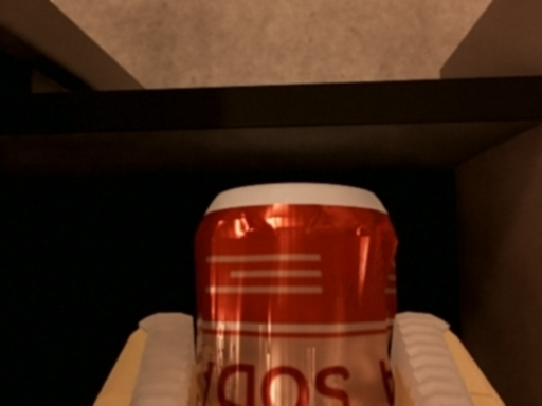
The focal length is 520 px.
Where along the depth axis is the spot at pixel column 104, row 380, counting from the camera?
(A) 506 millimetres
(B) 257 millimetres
(B) 257 millimetres
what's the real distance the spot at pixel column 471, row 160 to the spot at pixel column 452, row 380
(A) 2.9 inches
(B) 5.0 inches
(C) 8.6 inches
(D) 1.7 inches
(B) 5.0 inches
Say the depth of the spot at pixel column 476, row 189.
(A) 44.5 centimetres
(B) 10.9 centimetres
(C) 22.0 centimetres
(C) 22.0 centimetres
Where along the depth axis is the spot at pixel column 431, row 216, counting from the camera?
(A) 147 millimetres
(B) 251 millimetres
(B) 251 millimetres
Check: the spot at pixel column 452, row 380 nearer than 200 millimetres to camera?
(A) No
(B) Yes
(B) Yes
